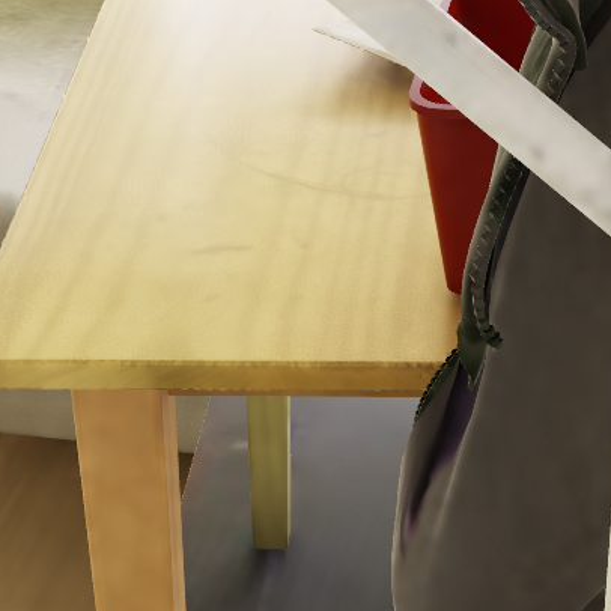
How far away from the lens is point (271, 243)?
0.968 metres

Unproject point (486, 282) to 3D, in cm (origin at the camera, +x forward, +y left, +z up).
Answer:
(68.4, -5.6, 0.7)

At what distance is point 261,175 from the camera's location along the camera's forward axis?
1.021 metres

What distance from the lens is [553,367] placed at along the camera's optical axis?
0.746 m

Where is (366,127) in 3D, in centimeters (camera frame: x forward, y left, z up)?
(105.6, -2.9, 8.5)

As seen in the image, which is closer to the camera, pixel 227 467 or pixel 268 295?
pixel 268 295

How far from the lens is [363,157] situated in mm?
1030

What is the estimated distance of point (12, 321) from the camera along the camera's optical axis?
0.925 metres

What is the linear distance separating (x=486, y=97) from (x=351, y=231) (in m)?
0.420

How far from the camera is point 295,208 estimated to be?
0.993 metres

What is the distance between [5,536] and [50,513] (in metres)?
0.057

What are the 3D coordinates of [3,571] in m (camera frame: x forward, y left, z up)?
(2.315, 0.313, -0.275)

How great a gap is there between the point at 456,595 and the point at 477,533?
2.4 cm

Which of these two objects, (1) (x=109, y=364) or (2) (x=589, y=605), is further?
(1) (x=109, y=364)

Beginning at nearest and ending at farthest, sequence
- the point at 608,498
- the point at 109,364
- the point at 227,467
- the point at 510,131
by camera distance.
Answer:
the point at 510,131 → the point at 608,498 → the point at 109,364 → the point at 227,467

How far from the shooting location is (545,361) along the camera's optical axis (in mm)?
743

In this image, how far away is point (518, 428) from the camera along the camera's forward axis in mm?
752

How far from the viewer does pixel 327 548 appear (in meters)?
1.628

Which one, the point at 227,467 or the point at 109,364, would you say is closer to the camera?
the point at 109,364

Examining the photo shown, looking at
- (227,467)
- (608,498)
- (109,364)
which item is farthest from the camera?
(227,467)

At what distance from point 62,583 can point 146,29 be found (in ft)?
4.004

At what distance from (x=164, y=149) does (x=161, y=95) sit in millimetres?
58

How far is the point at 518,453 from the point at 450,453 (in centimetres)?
8.5
